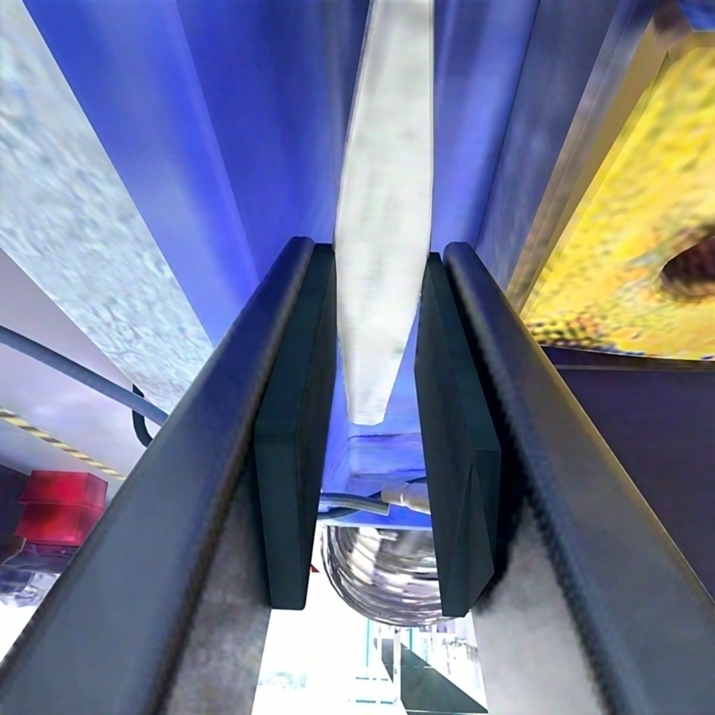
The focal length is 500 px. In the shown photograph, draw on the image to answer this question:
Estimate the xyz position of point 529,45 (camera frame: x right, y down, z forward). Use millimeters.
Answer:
(26, -46, 75)

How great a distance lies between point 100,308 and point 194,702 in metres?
0.157

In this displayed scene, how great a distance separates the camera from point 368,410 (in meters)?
0.128

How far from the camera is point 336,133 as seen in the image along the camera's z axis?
9.0 cm

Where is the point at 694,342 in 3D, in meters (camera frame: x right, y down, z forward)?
(0.066, -0.003, 0.098)

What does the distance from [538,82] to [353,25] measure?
28mm

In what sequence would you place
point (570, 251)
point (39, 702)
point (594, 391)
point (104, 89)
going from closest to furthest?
point (39, 702) < point (104, 89) < point (570, 251) < point (594, 391)

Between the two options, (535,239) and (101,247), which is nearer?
(535,239)

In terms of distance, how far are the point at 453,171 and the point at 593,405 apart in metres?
0.064

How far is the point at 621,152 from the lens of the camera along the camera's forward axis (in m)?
0.059

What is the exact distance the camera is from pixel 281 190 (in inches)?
3.13

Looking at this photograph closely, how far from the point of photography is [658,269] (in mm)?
78

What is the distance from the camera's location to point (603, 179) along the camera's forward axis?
2.47 inches

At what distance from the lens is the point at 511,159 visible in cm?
8.4

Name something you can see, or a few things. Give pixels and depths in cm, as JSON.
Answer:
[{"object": "blue-grey cord", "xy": [75, 369], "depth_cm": 19.6}]

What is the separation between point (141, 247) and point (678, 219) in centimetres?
11.8

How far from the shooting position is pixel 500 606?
0.037 meters

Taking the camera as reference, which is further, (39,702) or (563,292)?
(563,292)
